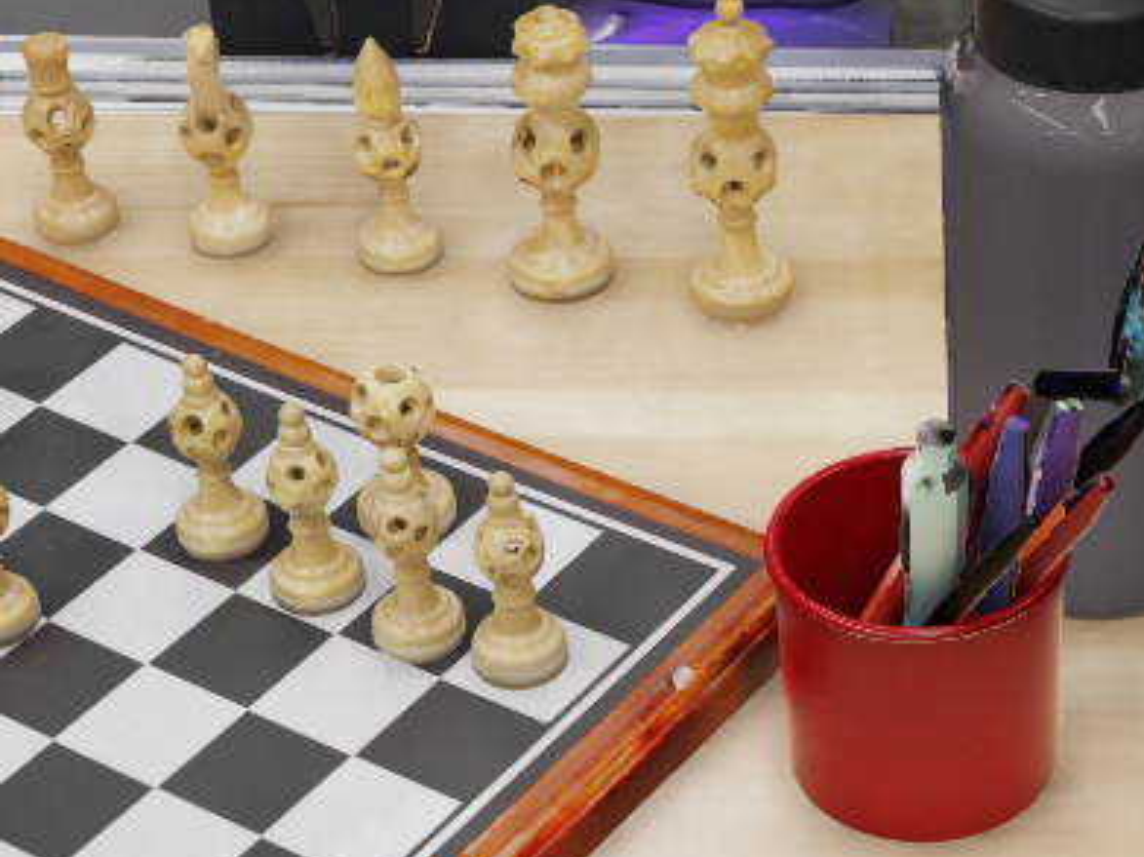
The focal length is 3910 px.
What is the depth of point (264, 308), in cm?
134.2
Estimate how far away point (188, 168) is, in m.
1.42
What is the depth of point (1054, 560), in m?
1.05
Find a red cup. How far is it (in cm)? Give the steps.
Pixel: (873, 729)
Edges: (781, 644), (1062, 644)
Span in the image = 1062 - 781 = 281 px
Physical span ≈ 7.8 cm
Distance = focal length · physical span / span in the image = 3910 · 7.8 / 281 = 108.5 cm
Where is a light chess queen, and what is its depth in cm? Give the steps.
Pixel: (557, 258)
Edges: (512, 155), (599, 155)
Span in the image = 599 - 512 = 87 px
Physical span ≈ 2.9 cm
Distance = focal length · physical span / span in the image = 3910 · 2.9 / 87 = 130.3 cm
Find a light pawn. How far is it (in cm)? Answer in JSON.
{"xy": [299, 475], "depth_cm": 115.8}
